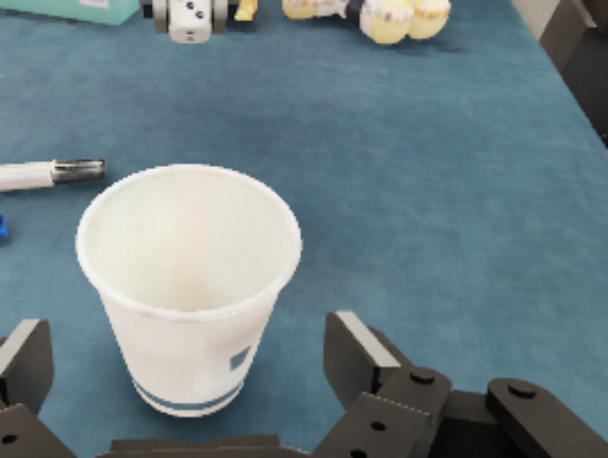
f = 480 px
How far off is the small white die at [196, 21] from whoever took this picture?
198 millimetres
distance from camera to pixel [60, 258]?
244 millimetres
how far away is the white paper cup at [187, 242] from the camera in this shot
205 millimetres
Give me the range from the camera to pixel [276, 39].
503 millimetres
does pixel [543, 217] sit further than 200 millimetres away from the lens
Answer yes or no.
yes
